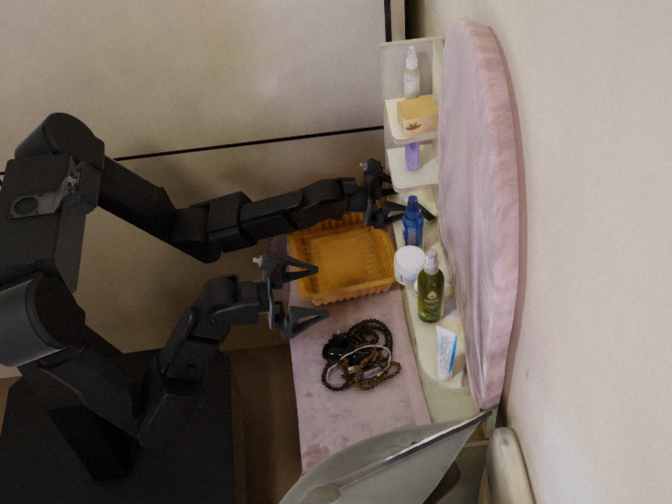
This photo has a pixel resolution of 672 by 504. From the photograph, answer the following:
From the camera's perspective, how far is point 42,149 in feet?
4.732

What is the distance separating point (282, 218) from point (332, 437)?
1.500 feet

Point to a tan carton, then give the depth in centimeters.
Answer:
(418,111), 141.9 centimeters

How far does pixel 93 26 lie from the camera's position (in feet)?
5.176

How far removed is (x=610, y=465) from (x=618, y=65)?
1.389 feet

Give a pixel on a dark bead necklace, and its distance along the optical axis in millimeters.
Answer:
(358, 332), 1575 millimeters

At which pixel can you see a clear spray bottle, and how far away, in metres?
(409, 92), 1.453 metres

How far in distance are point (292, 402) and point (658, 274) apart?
1.782 m

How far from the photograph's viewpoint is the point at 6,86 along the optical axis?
5.459 feet

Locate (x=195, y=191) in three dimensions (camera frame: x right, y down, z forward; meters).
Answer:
(-0.347, -0.150, 1.945)

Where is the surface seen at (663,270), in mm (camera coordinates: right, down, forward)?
(268, 15, 644)

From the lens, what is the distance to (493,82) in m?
1.008

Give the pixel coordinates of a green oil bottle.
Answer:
[428,286]

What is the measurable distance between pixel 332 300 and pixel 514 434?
49.1 centimetres

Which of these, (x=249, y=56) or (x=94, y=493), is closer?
(x=249, y=56)

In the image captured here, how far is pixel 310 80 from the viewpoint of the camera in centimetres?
172.0

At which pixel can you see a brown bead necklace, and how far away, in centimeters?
[394,374], 150.5 centimeters

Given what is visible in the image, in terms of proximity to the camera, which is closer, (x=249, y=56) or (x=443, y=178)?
(x=443, y=178)

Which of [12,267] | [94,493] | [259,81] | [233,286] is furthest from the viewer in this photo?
[94,493]

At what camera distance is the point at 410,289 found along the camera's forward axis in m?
1.526

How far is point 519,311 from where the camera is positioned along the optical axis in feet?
3.833

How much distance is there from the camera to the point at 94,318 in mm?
2289
